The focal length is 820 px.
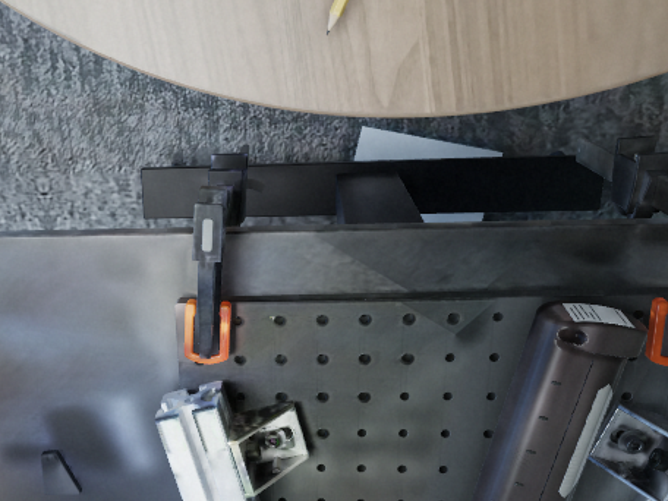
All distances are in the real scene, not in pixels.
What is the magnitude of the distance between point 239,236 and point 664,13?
0.865 ft

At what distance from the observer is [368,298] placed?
0.503m

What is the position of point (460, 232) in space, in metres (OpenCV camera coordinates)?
(0.071, -0.009, 0.505)

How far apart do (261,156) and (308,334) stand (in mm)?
774

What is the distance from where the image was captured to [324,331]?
1.658 ft

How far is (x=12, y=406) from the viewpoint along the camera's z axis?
1.730 feet

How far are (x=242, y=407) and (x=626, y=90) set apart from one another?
904mm

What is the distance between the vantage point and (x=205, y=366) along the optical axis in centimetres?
51.0

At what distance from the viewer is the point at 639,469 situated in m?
0.526

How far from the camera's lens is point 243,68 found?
51.4cm

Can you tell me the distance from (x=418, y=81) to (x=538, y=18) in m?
0.071

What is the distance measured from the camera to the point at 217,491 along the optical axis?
1.643 feet

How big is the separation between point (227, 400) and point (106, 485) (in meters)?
0.118

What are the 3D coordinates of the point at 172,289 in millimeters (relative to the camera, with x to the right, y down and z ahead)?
(-102, 24, 509)

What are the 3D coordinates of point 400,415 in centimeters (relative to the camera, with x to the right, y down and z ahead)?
(4.0, 10.3, 52.0)

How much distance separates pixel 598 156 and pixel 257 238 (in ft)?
0.925

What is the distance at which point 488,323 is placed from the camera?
50.6 cm

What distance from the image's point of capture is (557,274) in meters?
0.513
